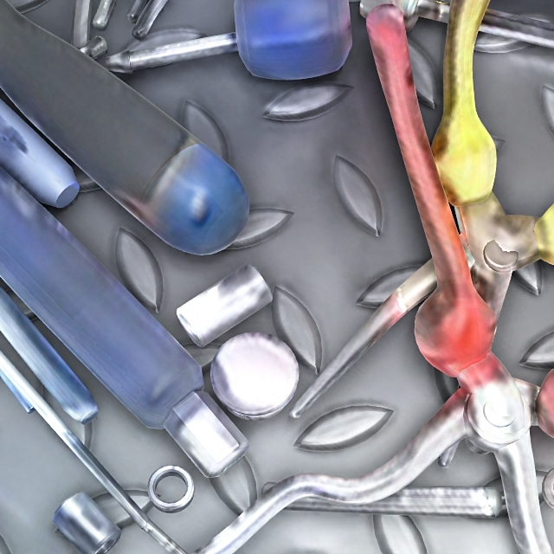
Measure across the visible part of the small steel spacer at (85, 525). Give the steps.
Physical size ≈ 1.8 cm
Opposite edges: (64, 502), (109, 550)
Size in pixels = √((109 − 64)² + (550 − 502)²) = 66 px
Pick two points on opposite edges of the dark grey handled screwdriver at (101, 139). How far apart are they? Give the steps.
Physical size ≈ 2.7 cm
Opposite edges: (79, 167), (139, 93)
Size in pixels = √((139 − 79)² + (167 − 93)²) = 95 px
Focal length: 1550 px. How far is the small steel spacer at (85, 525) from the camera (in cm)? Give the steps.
Distance from the camera = focal length × physical size / size in pixels = 1550 × 1.8 / 66 = 42.3 cm
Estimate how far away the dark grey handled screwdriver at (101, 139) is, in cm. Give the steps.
Distance from the camera = focal length × physical size / size in pixels = 1550 × 2.7 / 95 = 44.1 cm
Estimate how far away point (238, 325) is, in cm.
43.6
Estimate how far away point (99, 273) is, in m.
0.419
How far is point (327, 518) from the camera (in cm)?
41.3
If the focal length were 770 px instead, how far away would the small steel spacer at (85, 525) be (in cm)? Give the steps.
Distance from the camera = focal length × physical size / size in pixels = 770 × 1.8 / 66 = 21.0 cm
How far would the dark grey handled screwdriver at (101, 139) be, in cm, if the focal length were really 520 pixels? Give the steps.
Distance from the camera = focal length × physical size / size in pixels = 520 × 2.7 / 95 = 14.8 cm
